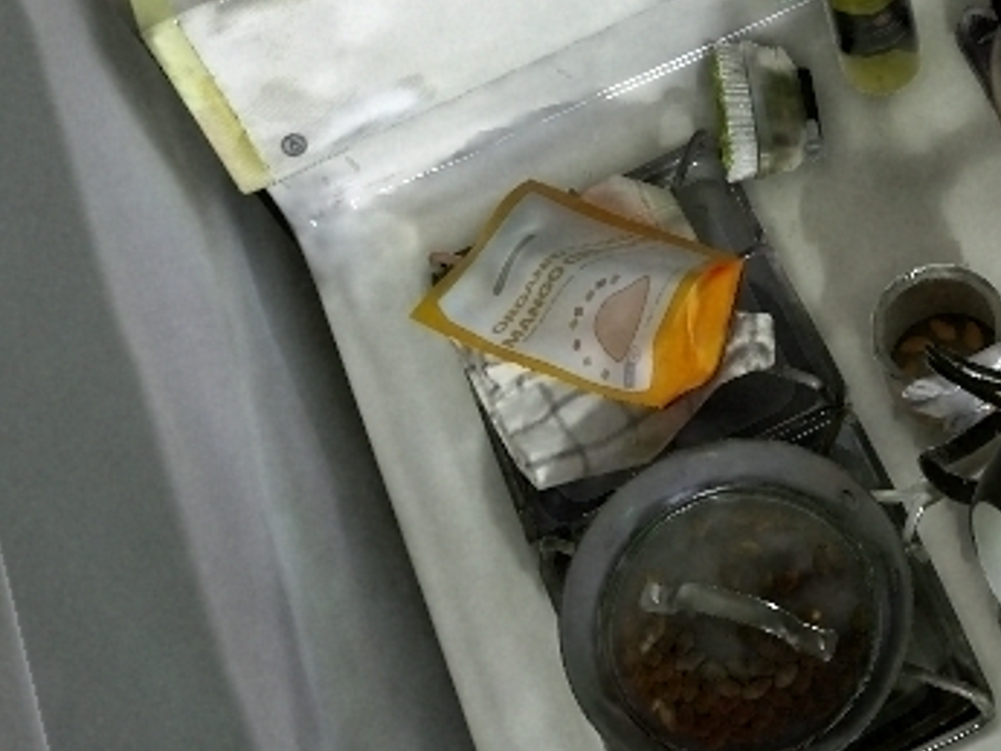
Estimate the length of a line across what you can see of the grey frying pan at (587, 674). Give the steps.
Real size ≈ 20.4 cm
Edges: (566, 569), (904, 652)
Size in pixels = sqrt((904 - 566)^2 + (652 - 569)^2) = 348 px
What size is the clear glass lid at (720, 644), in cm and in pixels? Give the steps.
Real size ≈ 16.5 cm
Edges: (638, 727), (841, 524)
Size in pixels = sqrt((841 - 638)^2 + (727 - 524)^2) = 287 px
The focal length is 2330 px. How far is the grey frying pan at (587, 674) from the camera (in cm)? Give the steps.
Depth = focal length * real size / size in pixels = 2330 * 20.4 / 348 = 136.6 cm
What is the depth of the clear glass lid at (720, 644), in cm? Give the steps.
Depth = focal length * real size / size in pixels = 2330 * 16.5 / 287 = 134.0 cm
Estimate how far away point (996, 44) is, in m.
1.531
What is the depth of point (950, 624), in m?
1.385
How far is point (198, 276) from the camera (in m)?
1.369
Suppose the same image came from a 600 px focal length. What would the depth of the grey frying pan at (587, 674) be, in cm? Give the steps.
Depth = focal length * real size / size in pixels = 600 * 20.4 / 348 = 35.2 cm
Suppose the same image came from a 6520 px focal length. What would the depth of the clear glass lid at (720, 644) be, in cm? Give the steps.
Depth = focal length * real size / size in pixels = 6520 * 16.5 / 287 = 374.8 cm
